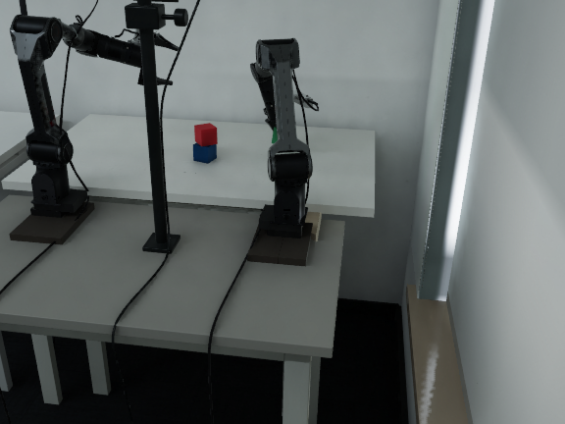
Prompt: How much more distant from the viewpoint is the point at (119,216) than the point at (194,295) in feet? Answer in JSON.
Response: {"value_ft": 1.0}

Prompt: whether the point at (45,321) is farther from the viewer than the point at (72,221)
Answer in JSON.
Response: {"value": false}

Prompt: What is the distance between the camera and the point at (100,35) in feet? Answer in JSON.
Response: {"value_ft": 5.4}

